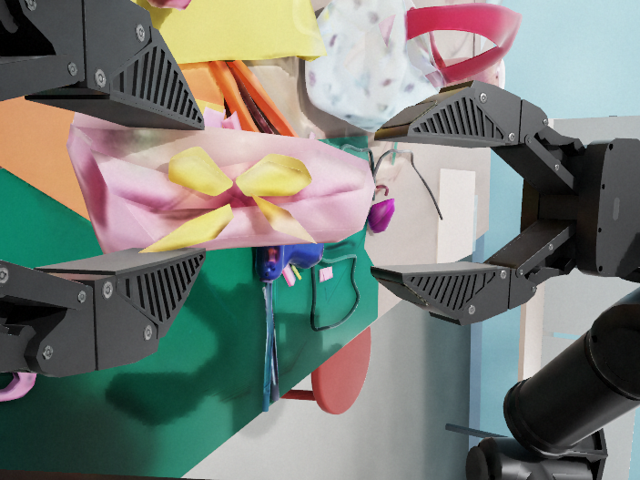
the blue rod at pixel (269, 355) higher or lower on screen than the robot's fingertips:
lower
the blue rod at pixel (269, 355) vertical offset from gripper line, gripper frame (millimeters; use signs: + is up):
-171
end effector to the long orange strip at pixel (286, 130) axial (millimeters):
358
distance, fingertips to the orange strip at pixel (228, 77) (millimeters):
298
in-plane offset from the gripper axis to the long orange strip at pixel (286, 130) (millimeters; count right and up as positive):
(-33, 66)
